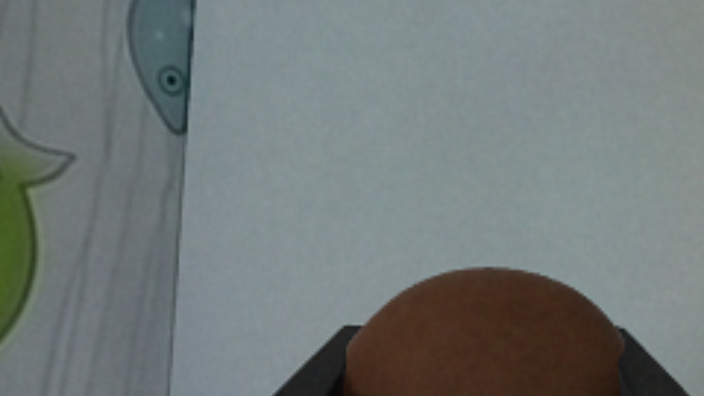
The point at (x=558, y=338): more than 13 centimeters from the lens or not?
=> no
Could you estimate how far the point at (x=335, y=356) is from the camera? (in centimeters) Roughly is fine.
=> 10 centimeters
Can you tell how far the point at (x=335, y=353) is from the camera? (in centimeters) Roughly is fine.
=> 10 centimeters
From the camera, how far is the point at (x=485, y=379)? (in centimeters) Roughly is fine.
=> 9 centimeters
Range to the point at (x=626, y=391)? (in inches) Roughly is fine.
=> 4 inches
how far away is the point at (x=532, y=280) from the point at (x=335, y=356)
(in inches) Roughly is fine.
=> 1 inch
